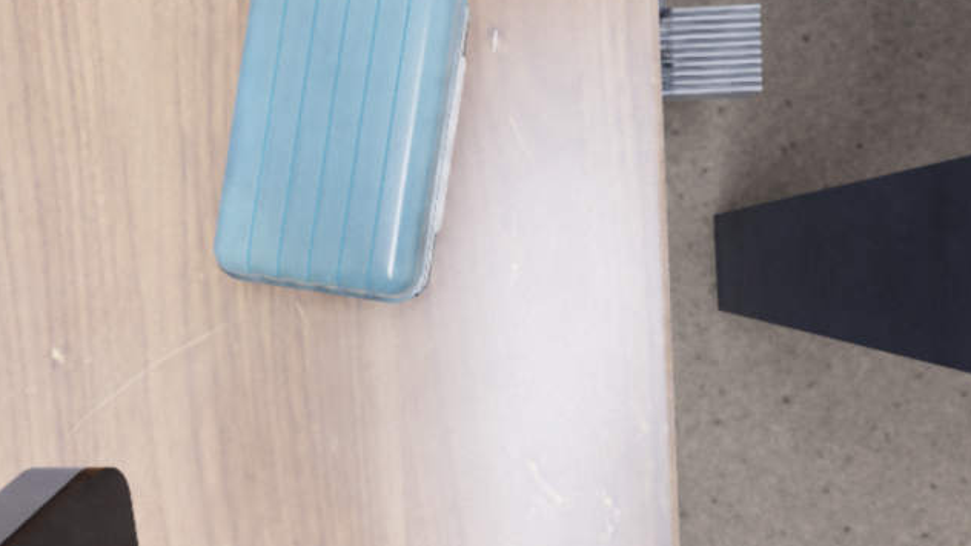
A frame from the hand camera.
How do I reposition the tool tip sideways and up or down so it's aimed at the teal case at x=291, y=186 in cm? left 8.8; up 0.1
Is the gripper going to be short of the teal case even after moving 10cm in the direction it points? Yep.
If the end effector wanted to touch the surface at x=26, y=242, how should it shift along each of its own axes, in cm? left 20.5; down 2.7; forward 23.3
